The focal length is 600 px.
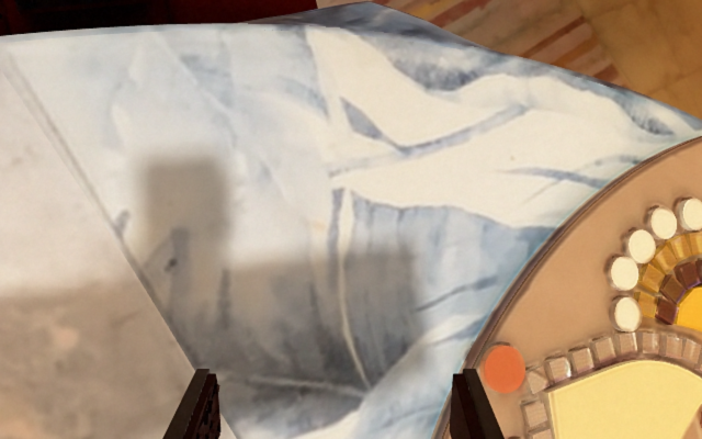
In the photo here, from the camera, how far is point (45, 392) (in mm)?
199

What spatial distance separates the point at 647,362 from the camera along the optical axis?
262 millimetres

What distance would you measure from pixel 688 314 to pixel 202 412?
226mm

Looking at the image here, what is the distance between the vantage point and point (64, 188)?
207 millimetres

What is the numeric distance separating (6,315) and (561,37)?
1.233 metres

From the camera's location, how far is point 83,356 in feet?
0.667

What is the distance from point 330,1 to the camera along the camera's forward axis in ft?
3.537

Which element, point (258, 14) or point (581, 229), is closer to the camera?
point (581, 229)

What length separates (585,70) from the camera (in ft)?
4.060

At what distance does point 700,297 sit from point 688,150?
7.0 centimetres

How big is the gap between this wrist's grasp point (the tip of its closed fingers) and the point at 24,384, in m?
0.107

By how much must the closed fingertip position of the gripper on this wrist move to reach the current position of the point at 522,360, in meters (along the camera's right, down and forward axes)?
(0.074, 0.006, 0.074)

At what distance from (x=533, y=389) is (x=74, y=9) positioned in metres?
0.638

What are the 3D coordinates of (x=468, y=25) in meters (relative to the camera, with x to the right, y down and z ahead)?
(0.229, -0.376, 1.162)

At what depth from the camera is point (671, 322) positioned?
26.8cm

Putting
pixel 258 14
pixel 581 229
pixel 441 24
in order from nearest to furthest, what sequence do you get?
pixel 581 229
pixel 258 14
pixel 441 24

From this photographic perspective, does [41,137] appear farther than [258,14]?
No

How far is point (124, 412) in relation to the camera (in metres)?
0.205

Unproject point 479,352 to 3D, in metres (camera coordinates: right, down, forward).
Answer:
(0.052, 0.054, 0.242)

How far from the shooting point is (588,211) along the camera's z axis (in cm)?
26.5

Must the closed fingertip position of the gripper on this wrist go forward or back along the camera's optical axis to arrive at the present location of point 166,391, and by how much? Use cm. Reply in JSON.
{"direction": "forward", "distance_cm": 4.1}

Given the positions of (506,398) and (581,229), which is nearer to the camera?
(506,398)

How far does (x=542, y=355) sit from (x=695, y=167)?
124 millimetres

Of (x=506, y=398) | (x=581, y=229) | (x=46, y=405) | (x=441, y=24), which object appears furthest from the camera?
(x=441, y=24)

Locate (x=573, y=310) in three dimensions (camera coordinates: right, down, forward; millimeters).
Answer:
(95, 39, 257)

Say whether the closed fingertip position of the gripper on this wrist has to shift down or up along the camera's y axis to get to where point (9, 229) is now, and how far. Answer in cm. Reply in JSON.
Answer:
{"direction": "up", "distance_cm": 4.8}

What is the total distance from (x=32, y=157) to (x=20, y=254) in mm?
33
